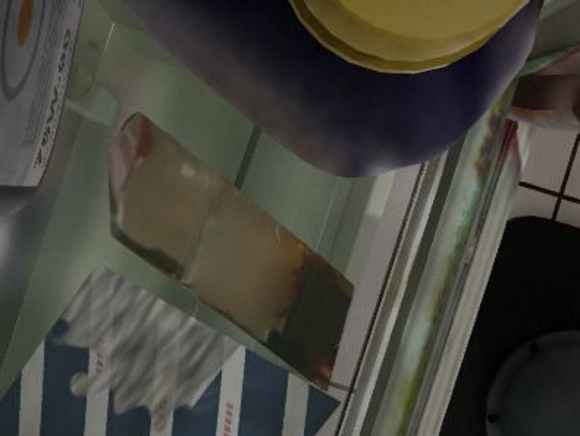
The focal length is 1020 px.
From where the picture was taken, the spot at (445, 112) is about 210 mm away.
From where the picture was taken, the spot at (317, 143) is about 275 mm away.
From where the picture was taken, the spot at (564, 263) is about 1253 mm away.
From where the picture was taken, the spot at (379, 18) is about 161 mm away.
From where the picture was taken, the spot at (410, 118) is about 211 mm away.
From where the picture was taken, the spot at (538, 288) is about 1251 mm away.
The spot at (495, 348) sits 1250 mm from the camera.
The estimated distance from the spot at (495, 348) to the spot at (538, 288) is 90 mm.
